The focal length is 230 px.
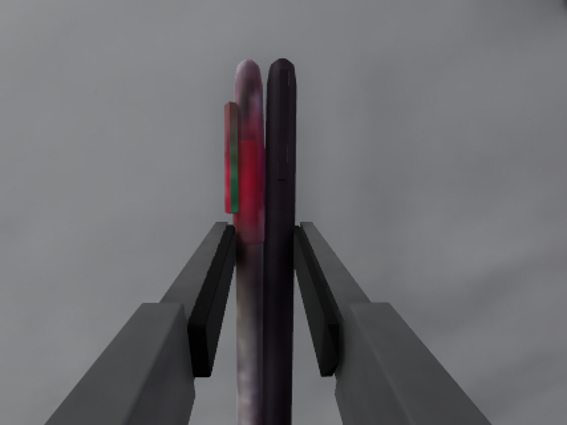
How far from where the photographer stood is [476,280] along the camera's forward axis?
0.15 meters

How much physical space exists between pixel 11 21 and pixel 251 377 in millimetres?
201

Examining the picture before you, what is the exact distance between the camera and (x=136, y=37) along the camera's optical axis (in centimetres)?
11.2

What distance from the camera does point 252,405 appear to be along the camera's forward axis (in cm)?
7.6

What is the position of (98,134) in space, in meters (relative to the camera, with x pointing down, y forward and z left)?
(-0.042, 0.115, 0.101)

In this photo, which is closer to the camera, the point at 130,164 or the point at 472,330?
the point at 130,164

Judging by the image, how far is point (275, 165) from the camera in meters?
0.07

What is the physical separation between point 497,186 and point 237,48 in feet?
0.55

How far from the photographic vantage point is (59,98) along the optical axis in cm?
11.1

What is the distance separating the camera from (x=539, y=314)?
0.16 metres

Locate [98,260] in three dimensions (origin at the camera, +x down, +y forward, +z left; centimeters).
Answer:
(2.8, 12.4, 10.9)

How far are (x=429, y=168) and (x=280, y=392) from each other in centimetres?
13.5

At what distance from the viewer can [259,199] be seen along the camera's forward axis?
75 mm

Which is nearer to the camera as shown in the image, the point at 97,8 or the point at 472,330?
the point at 97,8

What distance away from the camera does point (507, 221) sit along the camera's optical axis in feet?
0.49

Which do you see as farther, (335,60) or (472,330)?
(472,330)

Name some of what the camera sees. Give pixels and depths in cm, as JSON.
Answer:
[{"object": "black pen", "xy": [276, 288], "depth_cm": 7.5}]

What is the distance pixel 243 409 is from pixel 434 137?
0.16 meters
